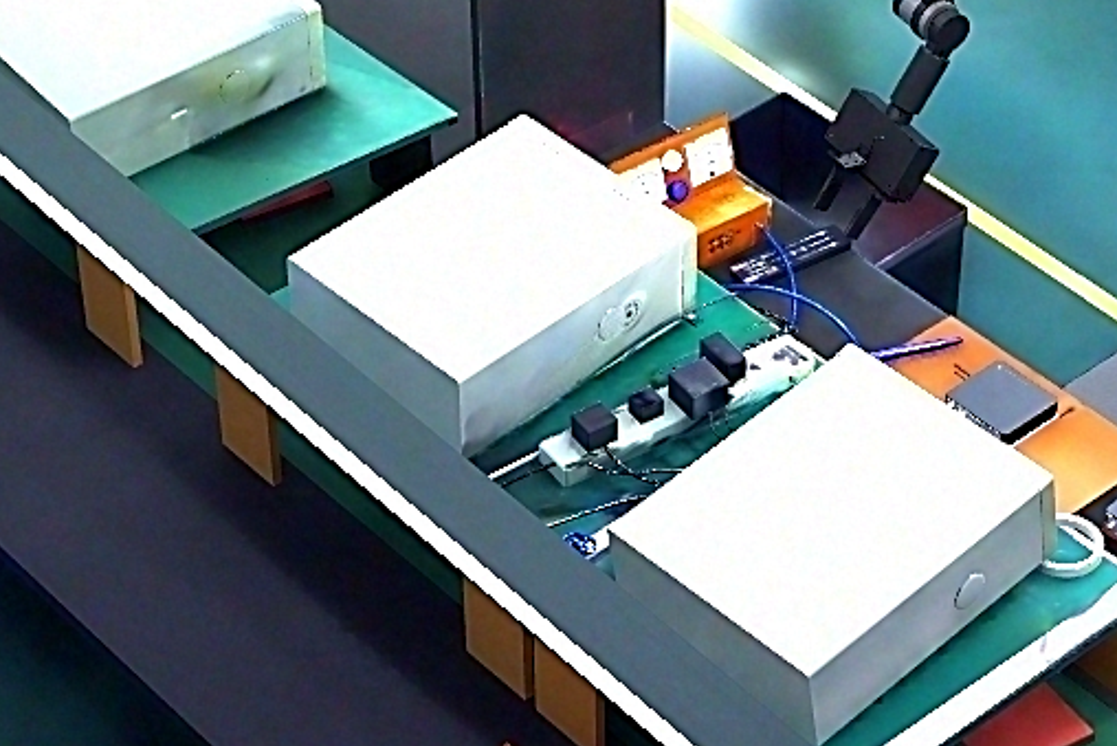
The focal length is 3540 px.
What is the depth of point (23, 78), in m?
4.71
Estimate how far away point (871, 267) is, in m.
4.86
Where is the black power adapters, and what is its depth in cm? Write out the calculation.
Position in the image: (720, 370)
Endpoints: (678, 406), (737, 347)
Size in the image = √((737 − 678)² + (406 − 347)²) = 83 px
Real size ≈ 10.6 cm
Distance = focal length × real size / size in the image = 3540 × 10.6 / 83 = 452.1 cm
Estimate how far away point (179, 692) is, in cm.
428.2
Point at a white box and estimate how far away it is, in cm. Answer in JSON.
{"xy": [500, 315], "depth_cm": 429.1}
